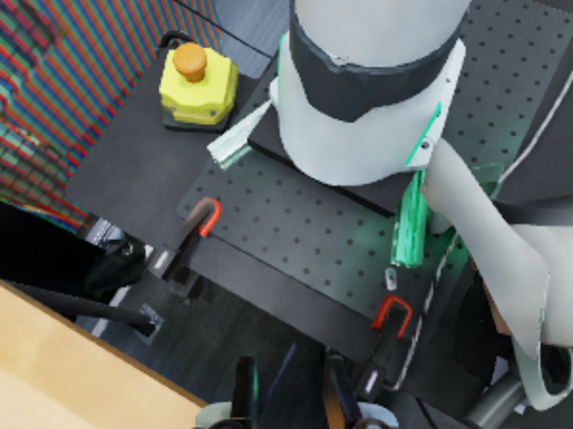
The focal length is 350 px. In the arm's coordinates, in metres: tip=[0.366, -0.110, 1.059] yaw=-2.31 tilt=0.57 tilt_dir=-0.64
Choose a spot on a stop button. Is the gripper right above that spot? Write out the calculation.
Stop button: pixel (206, 81)
Going straight down, the gripper lands at: (290, 352)
Offset right in the picture ≈ -0.092 m
Offset up in the picture ≈ 0.311 m
Picture right, in the arm's axes = (cos(yaw), sin(yaw)) = (cos(-2.31), sin(-2.31)) = (-0.674, -0.739)
Picture up, in the arm's axes = (-sin(yaw), cos(yaw)) = (0.739, -0.674)
Move = offset right × picture right + offset up × picture up = -0.092 × (-0.674, -0.739) + 0.311 × (0.739, -0.674) = (0.292, -0.142) m
New position = tip + move = (0.366, -0.110) + (0.292, -0.142) = (0.658, -0.252) m
Distance to move = √(0.292² + (-0.142)²) = 0.325 m
Lined up (within 0.02 m)? 0.325 ≥ 0.02, so no
